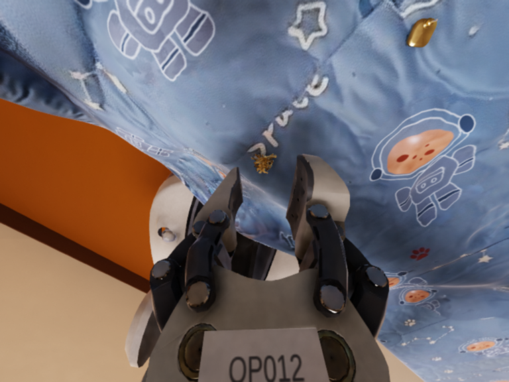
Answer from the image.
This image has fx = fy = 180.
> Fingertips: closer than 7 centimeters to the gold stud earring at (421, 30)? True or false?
false
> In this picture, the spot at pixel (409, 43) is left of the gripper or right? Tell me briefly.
The spot at pixel (409, 43)? right.
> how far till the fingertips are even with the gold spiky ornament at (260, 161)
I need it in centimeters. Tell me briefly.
1.8 centimeters.
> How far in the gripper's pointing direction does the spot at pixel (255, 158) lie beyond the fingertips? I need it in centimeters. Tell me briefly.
It's 2.0 centimeters.
